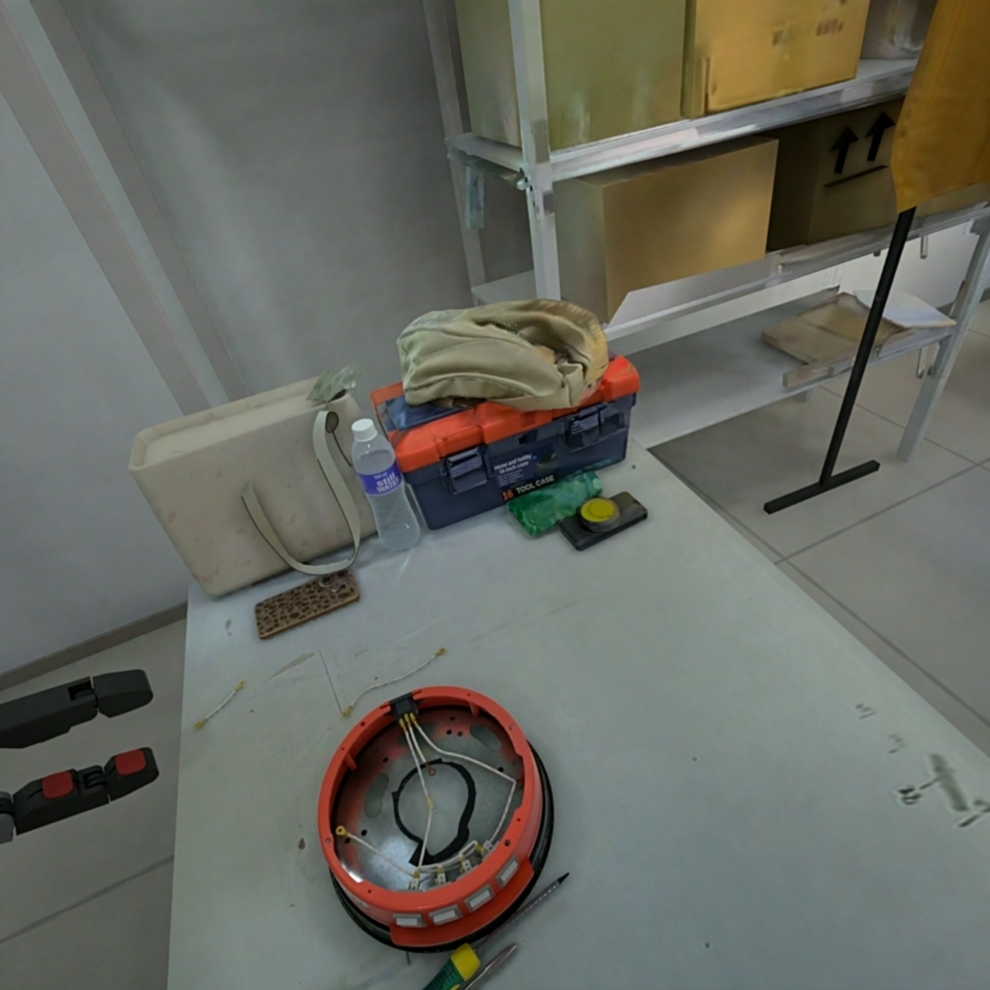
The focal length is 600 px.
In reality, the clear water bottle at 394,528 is 0.06 m wide.
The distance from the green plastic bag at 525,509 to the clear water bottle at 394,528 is 0.21 m.
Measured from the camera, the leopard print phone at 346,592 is 0.88 m away.
